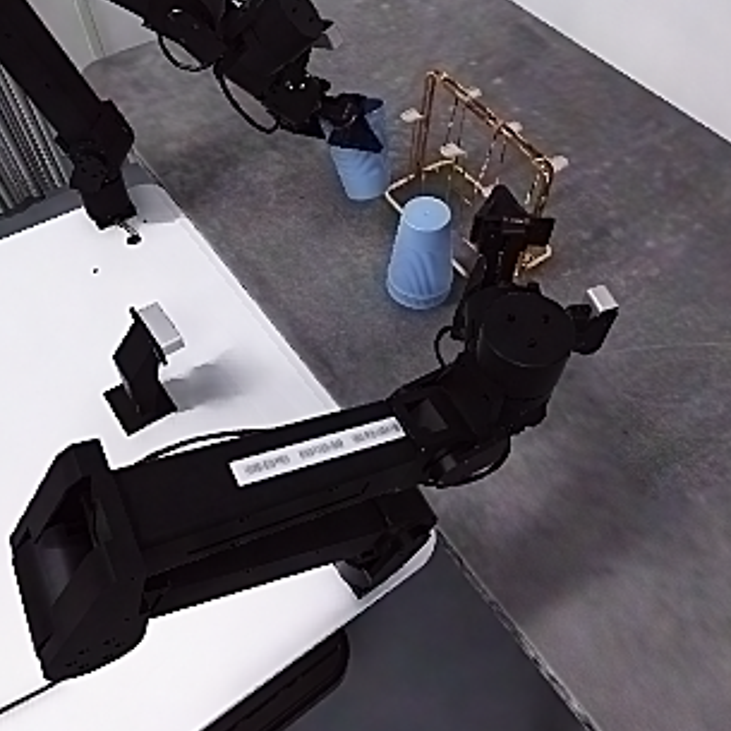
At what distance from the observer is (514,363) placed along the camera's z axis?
432 millimetres

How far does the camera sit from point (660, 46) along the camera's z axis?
1.081m

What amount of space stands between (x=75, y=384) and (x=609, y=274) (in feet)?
2.249

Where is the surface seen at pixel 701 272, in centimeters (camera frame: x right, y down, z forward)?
(45.4, -12.7, 90.0)

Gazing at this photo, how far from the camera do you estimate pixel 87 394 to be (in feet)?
2.563

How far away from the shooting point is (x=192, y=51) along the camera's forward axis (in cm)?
68.4

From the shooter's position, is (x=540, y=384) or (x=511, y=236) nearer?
(x=540, y=384)

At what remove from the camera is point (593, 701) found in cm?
61.8

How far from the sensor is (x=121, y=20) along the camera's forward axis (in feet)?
5.912

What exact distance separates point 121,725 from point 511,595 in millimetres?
371

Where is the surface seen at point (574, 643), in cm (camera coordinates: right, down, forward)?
(19.9, 26.2, 64.4)

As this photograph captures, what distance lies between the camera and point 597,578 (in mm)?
677

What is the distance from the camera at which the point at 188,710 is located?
0.604m

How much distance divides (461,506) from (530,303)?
0.323 metres

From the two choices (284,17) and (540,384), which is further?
(284,17)

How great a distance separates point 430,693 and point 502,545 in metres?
0.756

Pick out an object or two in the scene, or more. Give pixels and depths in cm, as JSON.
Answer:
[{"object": "blue cup", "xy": [351, 166], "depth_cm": 82.8}, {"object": "gold cup rack", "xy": [449, 152], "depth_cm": 81.1}]
